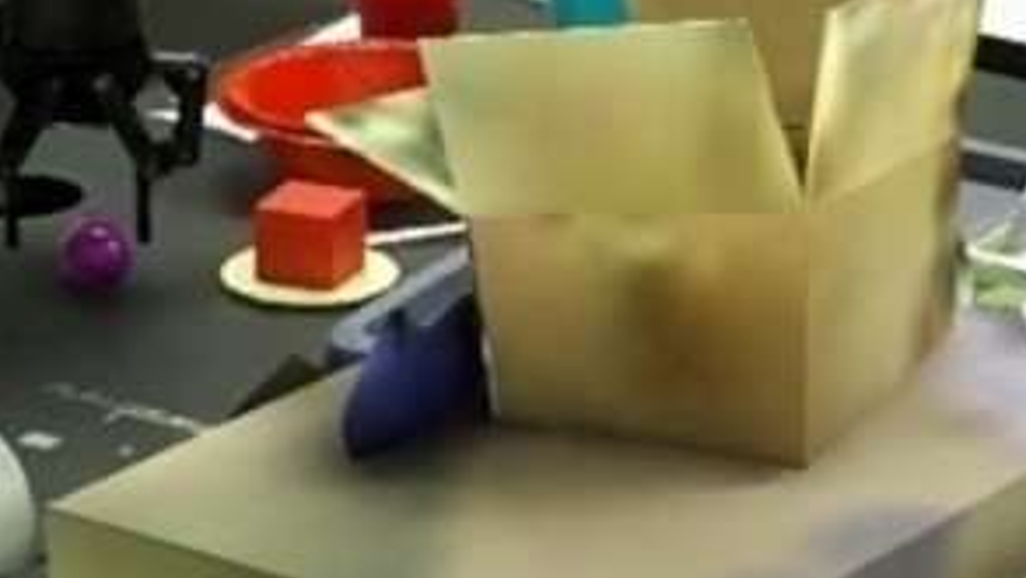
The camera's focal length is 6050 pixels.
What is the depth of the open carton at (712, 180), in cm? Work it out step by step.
Real size ≈ 25.6 cm
Edges: (339, 141), (958, 207)
Size in pixels = sqrt((958 - 339)^2 + (207 - 141)^2) = 623 px
Depth = focal length * real size / size in pixels = 6050 * 25.6 / 623 = 248.6 cm
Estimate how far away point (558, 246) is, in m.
2.415
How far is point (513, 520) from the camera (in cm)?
235.4
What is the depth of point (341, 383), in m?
2.489
